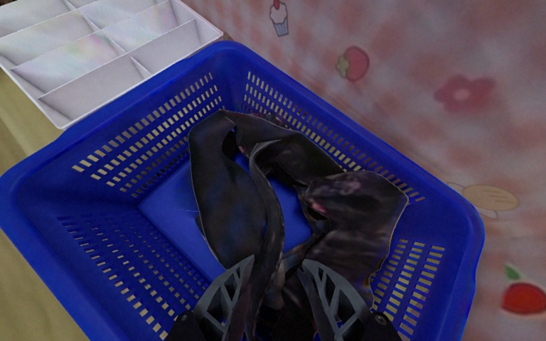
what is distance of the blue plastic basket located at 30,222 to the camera approximately 5.0 inches
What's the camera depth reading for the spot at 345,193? approximately 7.3 inches
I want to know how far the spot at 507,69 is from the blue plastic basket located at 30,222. approximately 14.6 inches
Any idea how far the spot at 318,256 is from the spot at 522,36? approximately 8.6 inches
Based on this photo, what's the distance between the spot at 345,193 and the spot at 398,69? approximately 5.3 inches
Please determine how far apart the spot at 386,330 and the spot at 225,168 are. approximately 7.6 inches
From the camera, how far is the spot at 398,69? approximately 6.6 inches
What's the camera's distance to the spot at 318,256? approximately 6.7 inches
